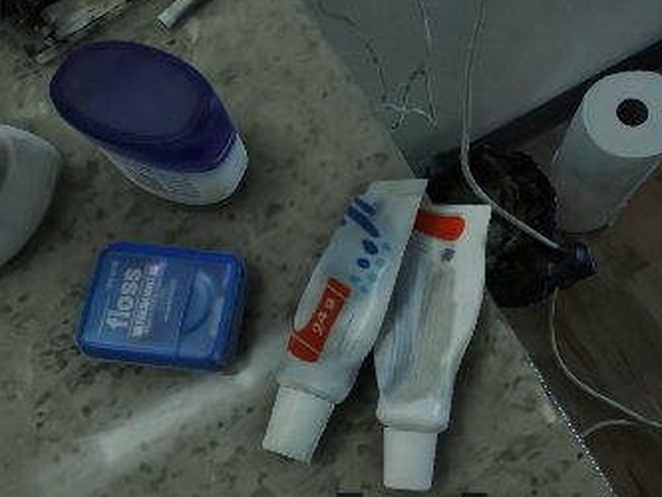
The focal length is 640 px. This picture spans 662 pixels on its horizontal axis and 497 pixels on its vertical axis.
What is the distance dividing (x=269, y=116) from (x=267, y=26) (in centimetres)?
4.4

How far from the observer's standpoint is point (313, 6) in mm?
582

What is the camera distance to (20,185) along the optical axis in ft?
0.80

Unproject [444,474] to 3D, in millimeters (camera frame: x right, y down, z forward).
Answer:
(40, 75, 216)

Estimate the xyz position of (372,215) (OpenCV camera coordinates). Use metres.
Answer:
(0.017, -0.012, 0.232)

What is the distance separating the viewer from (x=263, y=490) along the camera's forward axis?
22.3 cm

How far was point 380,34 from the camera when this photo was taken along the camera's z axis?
66.7 cm

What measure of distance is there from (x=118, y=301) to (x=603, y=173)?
74.4 centimetres

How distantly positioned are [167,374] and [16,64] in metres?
0.15

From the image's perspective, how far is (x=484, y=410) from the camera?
22.0cm

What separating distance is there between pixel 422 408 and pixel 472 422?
0.099ft

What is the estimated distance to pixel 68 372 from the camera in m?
0.24

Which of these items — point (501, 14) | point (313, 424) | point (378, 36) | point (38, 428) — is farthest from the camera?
point (501, 14)

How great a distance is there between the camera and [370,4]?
61.6cm

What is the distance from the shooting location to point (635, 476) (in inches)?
38.04

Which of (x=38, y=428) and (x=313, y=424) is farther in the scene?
(x=38, y=428)

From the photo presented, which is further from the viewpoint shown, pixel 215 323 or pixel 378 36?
pixel 378 36
